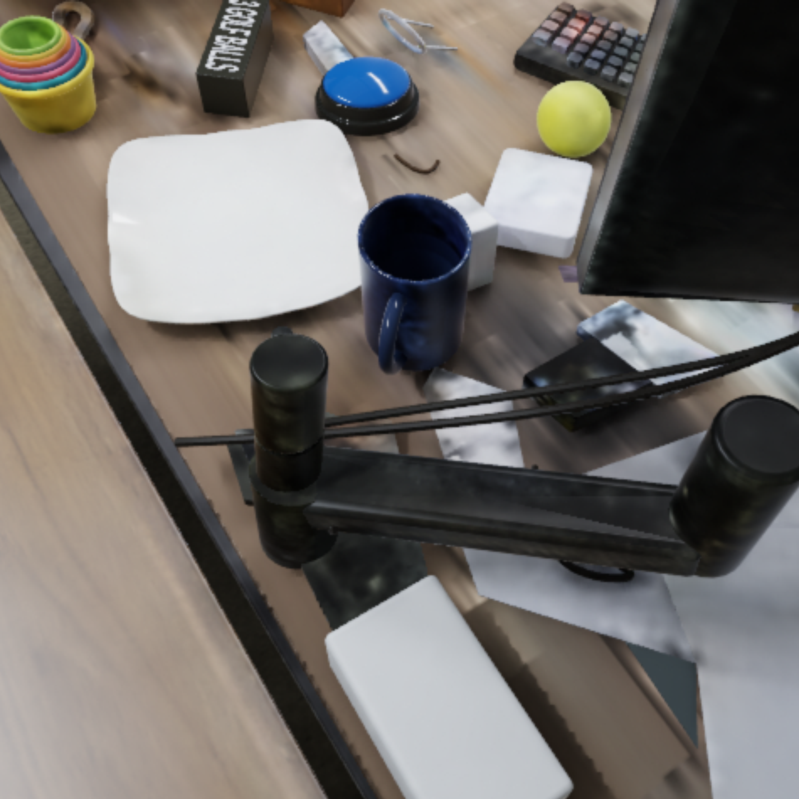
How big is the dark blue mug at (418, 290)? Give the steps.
Real span ≈ 12.4 cm
Endpoints: (411, 193), (424, 369)
Span in the image = √((424 − 411)² + (369 − 193)²) = 176 px
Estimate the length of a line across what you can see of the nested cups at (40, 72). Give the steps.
Real span ≈ 9.3 cm
Endpoints: (40, 16), (40, 132)
Span in the image = 132 − 16 = 116 px
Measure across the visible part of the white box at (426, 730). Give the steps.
Real span ≈ 7.7 cm
Endpoints: (383, 759), (504, 679)
Span in the image = √((504 − 383)² + (759 − 679)²) = 145 px
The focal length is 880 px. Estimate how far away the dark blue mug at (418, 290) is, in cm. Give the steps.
Distance = focal length × real span / span in the image = 880 × 12.4 / 176 = 62.0 cm
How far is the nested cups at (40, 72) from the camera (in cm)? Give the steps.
Distance = focal length × real span / span in the image = 880 × 9.3 / 116 = 70.6 cm
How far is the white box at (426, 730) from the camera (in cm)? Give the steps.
Distance = focal length × real span / span in the image = 880 × 7.7 / 145 = 46.7 cm
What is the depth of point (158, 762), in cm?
44.5
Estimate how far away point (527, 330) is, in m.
0.68
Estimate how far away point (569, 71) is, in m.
0.83
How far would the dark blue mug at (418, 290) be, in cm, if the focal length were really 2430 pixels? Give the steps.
Distance = focal length × real span / span in the image = 2430 × 12.4 / 176 = 171.2 cm
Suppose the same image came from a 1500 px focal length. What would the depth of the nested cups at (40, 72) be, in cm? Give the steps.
Distance = focal length × real span / span in the image = 1500 × 9.3 / 116 = 120.3 cm
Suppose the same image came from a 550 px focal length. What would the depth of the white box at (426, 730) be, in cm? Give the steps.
Distance = focal length × real span / span in the image = 550 × 7.7 / 145 = 29.2 cm
